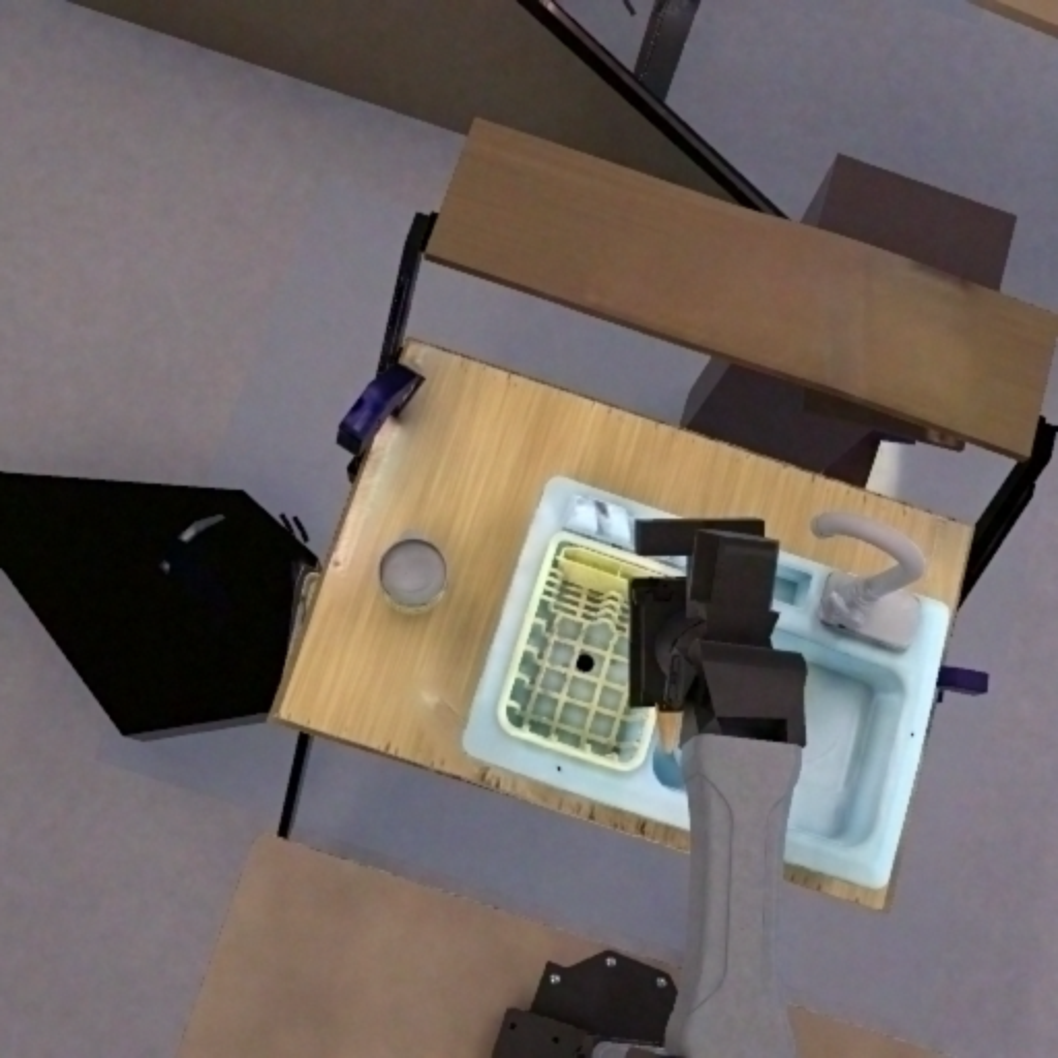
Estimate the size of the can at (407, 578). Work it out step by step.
Physical size ~ 6.8 cm
Edge pixels: (386, 600), (440, 547)
Size in the image = sqrt((440 - 386)**2 + (600 - 547)**2) = 76 px
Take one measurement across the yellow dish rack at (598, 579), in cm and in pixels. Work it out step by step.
Physical size ~ 18.6 cm
Edge pixels: (564, 753), (627, 551)
Size in the image = sqrt((627 - 564)**2 + (753 - 551)**2) = 212 px
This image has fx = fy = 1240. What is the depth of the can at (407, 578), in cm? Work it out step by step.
Depth = focal length * physical size / size in the image = 1240 * 6.8 / 76 = 110.9 cm
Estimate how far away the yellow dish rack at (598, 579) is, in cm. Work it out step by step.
Depth = focal length * physical size / size in the image = 1240 * 18.6 / 212 = 108.8 cm
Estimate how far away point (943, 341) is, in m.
1.194
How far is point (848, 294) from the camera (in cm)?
119.6
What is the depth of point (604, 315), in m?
1.172
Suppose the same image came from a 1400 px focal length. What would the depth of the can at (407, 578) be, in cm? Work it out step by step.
Depth = focal length * physical size / size in the image = 1400 * 6.8 / 76 = 125.3 cm
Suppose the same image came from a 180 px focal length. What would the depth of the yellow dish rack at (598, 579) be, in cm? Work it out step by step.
Depth = focal length * physical size / size in the image = 180 * 18.6 / 212 = 15.8 cm
